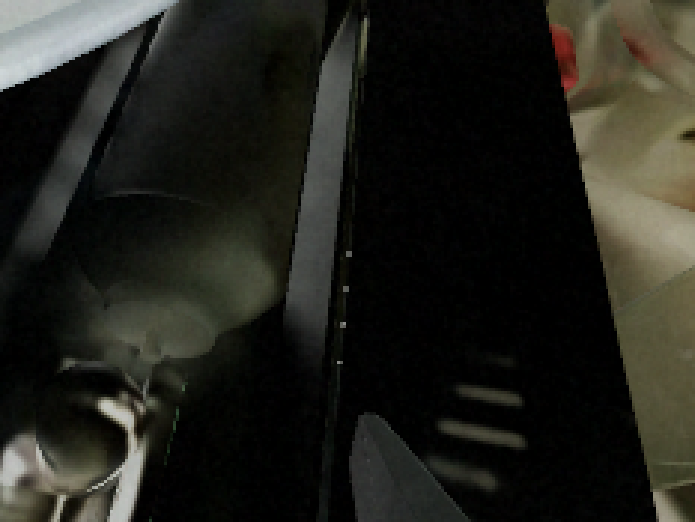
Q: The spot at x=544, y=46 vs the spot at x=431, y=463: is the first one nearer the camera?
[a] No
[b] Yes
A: a
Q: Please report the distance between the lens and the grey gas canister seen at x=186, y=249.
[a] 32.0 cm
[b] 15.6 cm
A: b
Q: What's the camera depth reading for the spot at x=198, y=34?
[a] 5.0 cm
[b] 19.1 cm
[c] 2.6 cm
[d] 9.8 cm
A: b
